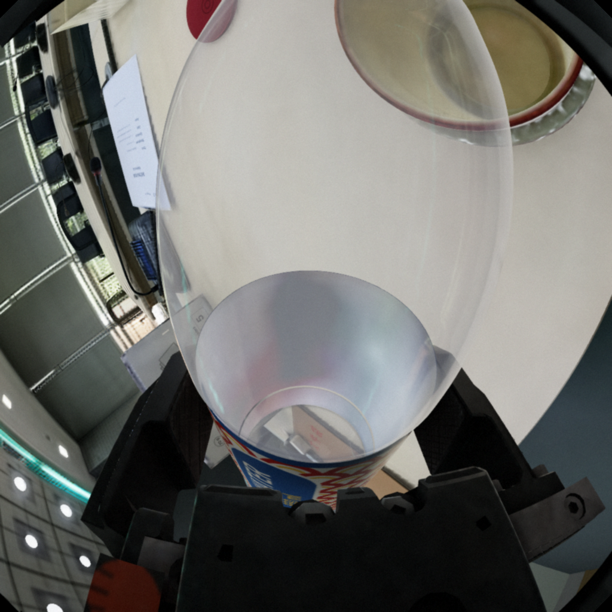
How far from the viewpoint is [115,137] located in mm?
449

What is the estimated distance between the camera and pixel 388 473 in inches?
18.32

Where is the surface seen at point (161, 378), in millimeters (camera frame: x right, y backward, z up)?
(-36, -65, -18)

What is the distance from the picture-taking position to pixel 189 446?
0.063 m

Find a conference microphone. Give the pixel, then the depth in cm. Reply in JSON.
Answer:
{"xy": [144, 249], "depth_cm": 58.9}

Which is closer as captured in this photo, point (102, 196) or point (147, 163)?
point (147, 163)

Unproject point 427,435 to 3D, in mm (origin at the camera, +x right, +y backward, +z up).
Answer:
(36, -74, -38)

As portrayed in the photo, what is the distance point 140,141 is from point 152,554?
0.558m

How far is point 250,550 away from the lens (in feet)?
0.064

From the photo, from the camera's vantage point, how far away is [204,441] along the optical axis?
75mm

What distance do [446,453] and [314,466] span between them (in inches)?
1.48

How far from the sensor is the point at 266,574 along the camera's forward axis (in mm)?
17

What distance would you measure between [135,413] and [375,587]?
66 mm

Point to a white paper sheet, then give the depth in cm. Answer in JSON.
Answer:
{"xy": [134, 121], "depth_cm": 37.0}

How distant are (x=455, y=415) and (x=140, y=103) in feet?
1.788

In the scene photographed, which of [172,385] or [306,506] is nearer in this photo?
[306,506]

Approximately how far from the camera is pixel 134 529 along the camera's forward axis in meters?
0.026

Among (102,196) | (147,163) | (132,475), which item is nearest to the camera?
(132,475)

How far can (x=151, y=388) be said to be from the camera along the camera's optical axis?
0.229 feet
